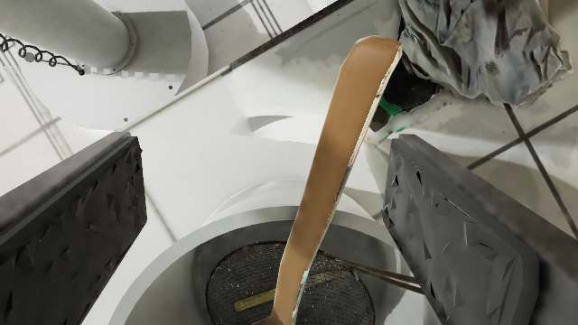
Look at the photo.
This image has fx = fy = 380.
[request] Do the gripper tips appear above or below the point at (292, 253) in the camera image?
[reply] above
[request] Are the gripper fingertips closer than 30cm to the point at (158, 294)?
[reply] no
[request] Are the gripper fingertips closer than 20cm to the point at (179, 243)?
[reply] no
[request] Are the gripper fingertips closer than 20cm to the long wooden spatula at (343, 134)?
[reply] yes
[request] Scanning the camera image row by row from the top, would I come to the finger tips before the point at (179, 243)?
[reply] yes
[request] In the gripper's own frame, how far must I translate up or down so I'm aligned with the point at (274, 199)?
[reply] down 13.4cm
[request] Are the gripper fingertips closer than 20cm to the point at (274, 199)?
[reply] no
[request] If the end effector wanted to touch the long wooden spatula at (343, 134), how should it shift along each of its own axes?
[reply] right 4.1cm / down 2.1cm / forward 12.1cm
